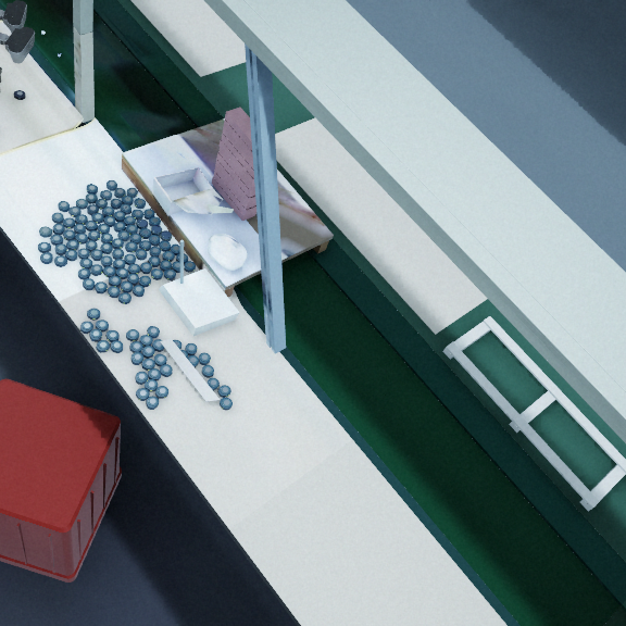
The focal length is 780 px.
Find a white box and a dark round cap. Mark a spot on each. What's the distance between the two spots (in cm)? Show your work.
White box: pixel (192, 295), depth ≈ 194.8 cm
Dark round cap: pixel (86, 273), depth ≈ 192.9 cm
Gap across the image ≈ 26.5 cm
Depth gap = 194.8 - 192.9 = 1.9 cm
Distance = √(gap across the image² + depth gap²) = √(26.5² + 1.9²) = 26.6 cm
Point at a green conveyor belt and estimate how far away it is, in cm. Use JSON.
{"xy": [433, 438], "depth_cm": 197.2}
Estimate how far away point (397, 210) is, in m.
2.35
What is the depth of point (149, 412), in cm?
179.2
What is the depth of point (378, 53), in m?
1.50
